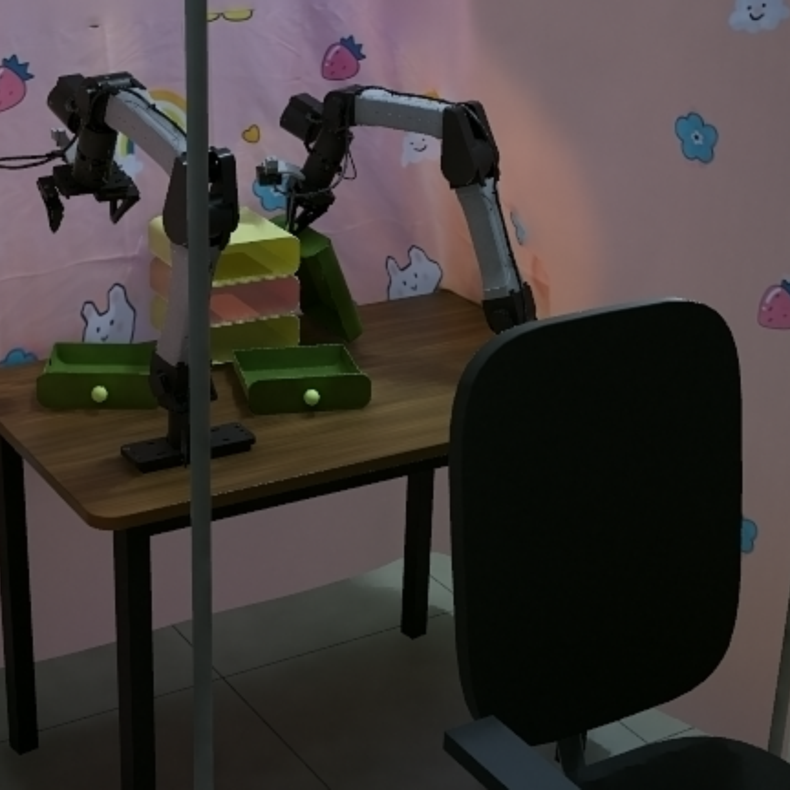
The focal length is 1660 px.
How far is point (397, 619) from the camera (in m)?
3.569
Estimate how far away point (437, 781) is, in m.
3.031
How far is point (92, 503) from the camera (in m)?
2.371
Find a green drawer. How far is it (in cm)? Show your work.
Pixel: (322, 304)
Endpoints: (299, 232), (338, 336)
Span in pixels = √((338 - 299)² + (336 - 232)²) = 111 px
Actual span ≈ 21.0 cm
Depth = focal length × actual span / span in pixels = 1660 × 21.0 / 111 = 314.1 cm
